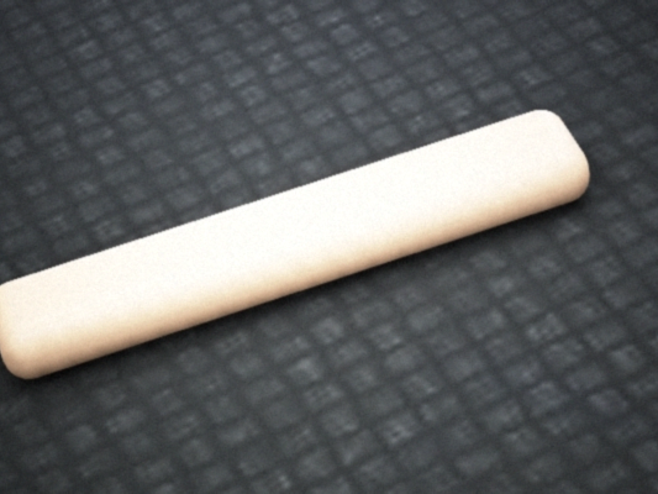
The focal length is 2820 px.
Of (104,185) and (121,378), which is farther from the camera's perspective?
(104,185)

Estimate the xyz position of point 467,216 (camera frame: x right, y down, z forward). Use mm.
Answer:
(26, -6, 524)

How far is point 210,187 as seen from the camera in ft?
1.84

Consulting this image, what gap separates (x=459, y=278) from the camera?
20.50 inches

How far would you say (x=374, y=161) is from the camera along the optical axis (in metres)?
0.56

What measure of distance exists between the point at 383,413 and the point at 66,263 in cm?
7.3

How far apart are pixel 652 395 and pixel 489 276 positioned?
4.9cm

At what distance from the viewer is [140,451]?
499mm

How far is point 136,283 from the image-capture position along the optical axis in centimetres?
51.8

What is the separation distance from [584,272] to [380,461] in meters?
0.06

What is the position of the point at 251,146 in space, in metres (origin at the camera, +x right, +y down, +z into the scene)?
(-0.016, -0.020, 0.569)

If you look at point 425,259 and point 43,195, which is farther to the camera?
point 43,195

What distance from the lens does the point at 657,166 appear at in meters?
0.54

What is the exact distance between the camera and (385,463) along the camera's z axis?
483 millimetres

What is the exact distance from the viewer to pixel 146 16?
618mm

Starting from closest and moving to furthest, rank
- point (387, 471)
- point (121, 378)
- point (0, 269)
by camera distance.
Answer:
point (387, 471)
point (121, 378)
point (0, 269)

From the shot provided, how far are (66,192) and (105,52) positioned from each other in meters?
0.05
